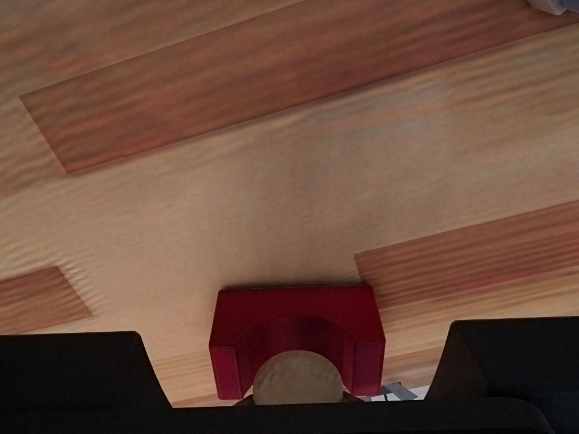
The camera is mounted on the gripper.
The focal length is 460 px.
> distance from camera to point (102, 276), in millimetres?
About 176 millimetres
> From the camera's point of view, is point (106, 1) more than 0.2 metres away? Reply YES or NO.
NO
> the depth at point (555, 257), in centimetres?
About 17.2 centimetres
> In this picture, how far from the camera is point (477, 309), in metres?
About 0.187 metres
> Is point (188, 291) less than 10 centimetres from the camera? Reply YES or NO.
NO
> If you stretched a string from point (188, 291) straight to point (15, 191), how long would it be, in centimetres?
About 7.0 centimetres
